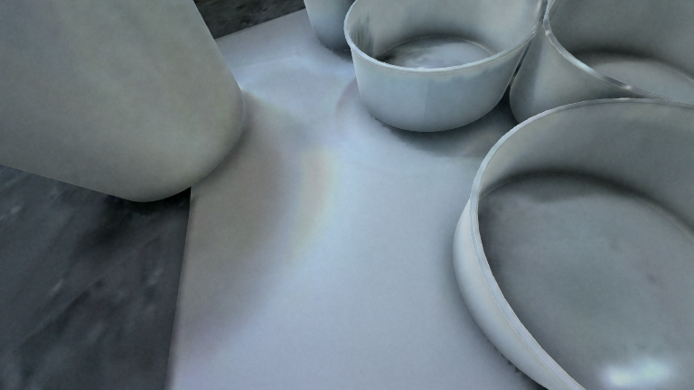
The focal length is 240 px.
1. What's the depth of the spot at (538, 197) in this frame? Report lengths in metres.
approximately 0.048 meters
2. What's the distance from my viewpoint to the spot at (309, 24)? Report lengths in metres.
approximately 0.096 meters
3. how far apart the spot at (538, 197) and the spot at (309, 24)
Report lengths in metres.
approximately 0.098 meters
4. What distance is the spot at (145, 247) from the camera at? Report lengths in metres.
approximately 0.064 meters
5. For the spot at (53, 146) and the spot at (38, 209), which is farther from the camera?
the spot at (38, 209)
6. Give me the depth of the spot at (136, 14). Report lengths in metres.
approximately 0.042 meters
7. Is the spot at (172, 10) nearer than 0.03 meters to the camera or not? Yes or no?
no
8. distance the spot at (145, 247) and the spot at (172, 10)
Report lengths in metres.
approximately 0.056 meters
